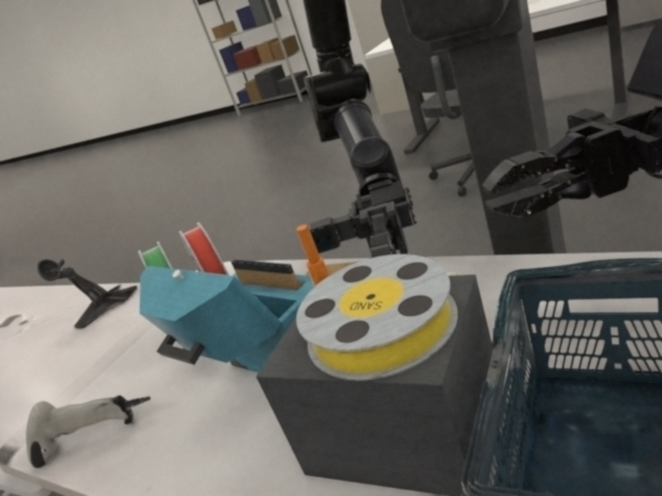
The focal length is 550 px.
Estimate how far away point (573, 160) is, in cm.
67.9
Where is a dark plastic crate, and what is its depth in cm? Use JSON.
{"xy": [587, 429], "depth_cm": 59.6}
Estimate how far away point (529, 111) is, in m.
1.188
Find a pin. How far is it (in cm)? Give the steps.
Pixel: (309, 251)
Edges: (300, 225), (315, 263)
Size in pixels = sqrt((315 - 300)**2 + (263 - 225)**2) = 41 px
Actual size ~ 5.2 cm
Distance from the camera = focal length * actual size / size in pixels = 550 * 5.2 / 41 = 69.8 cm
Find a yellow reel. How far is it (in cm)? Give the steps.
Pixel: (346, 309)
Edges: (307, 341), (449, 294)
Size in pixels = sqrt((449 - 307)**2 + (341 - 294)**2) = 150 px
Actual size ~ 15.0 cm
Distance from the camera = focal length * actual size / size in pixels = 550 * 15.0 / 150 = 55.0 cm
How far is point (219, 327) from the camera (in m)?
0.718
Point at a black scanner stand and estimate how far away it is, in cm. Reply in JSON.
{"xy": [99, 300], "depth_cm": 138.6}
